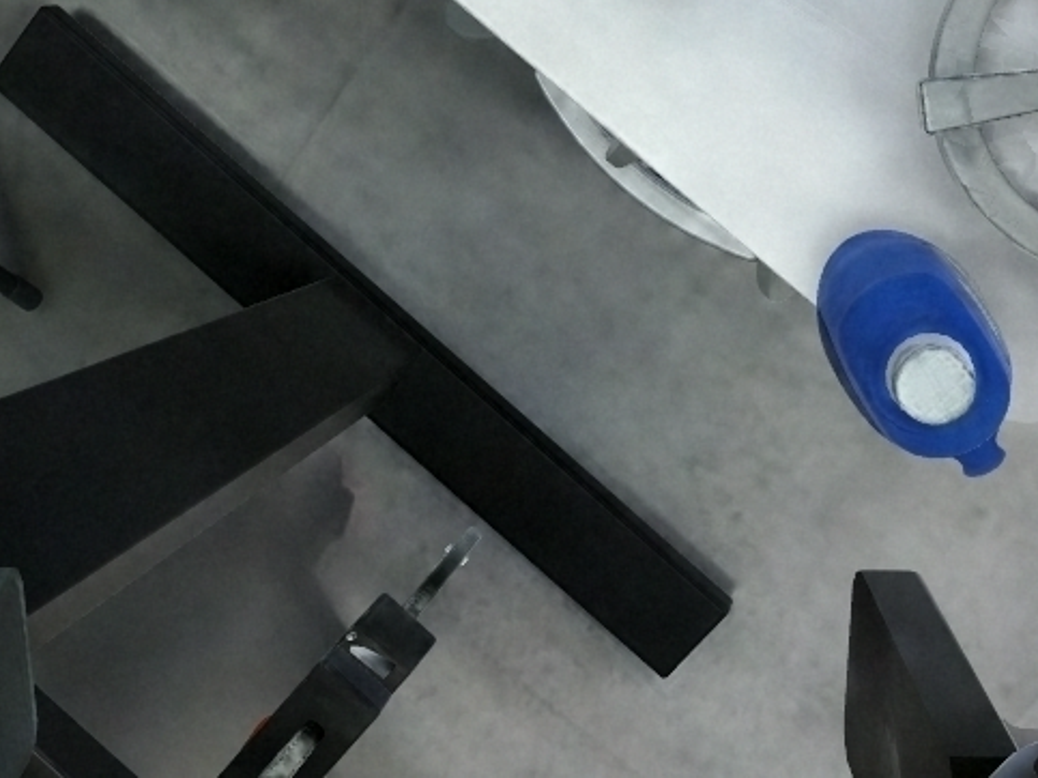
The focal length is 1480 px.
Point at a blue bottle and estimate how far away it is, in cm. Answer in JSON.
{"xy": [920, 282], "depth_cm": 41.3}
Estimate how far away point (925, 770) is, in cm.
12.3
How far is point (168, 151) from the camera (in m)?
0.98
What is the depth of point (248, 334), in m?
0.79
